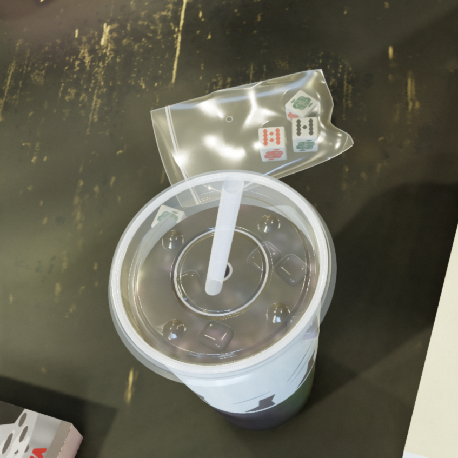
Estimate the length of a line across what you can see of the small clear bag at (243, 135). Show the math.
Actual size ~ 11.0 cm
Opposite edges: (160, 154), (331, 116)
Size in pixels = sqrt((331 - 160)**2 + (154 - 116)**2) = 175 px
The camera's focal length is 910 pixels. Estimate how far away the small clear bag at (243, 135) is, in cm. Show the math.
Depth = focal length * actual size / size in pixels = 910 * 11.0 / 175 = 57.2 cm
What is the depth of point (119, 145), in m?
0.588
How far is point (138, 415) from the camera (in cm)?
49.8
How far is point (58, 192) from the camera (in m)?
0.575
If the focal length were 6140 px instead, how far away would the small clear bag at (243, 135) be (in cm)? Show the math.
Depth = focal length * actual size / size in pixels = 6140 * 11.0 / 175 = 385.9 cm
